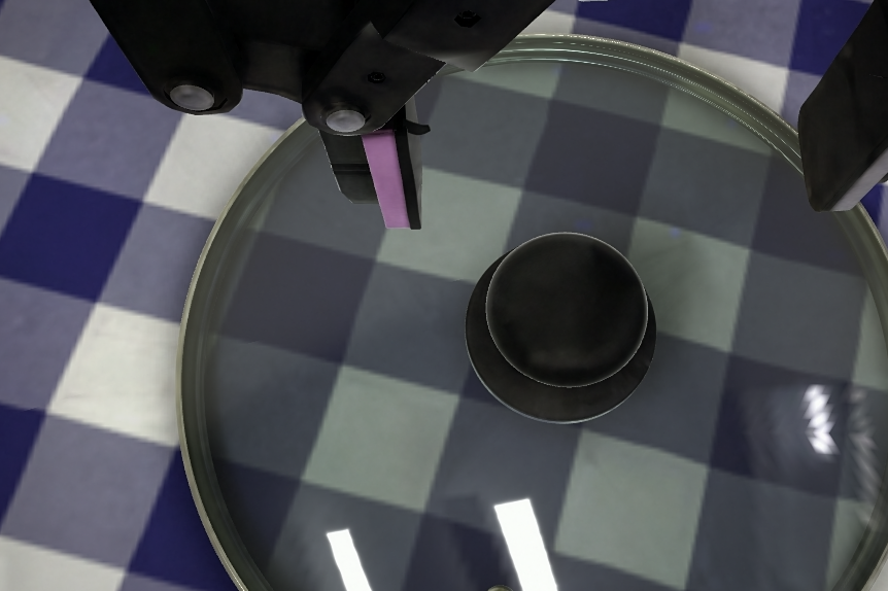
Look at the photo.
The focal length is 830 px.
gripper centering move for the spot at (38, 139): left: 7.4 in, up: 3.2 in
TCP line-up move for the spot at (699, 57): right: 2.3 in, up: 4.9 in
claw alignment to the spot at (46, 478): left: 6.5 in, down: 1.6 in
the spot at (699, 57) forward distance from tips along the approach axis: 4.9 in
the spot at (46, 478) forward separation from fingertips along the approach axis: 4.8 in
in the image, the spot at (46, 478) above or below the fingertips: below
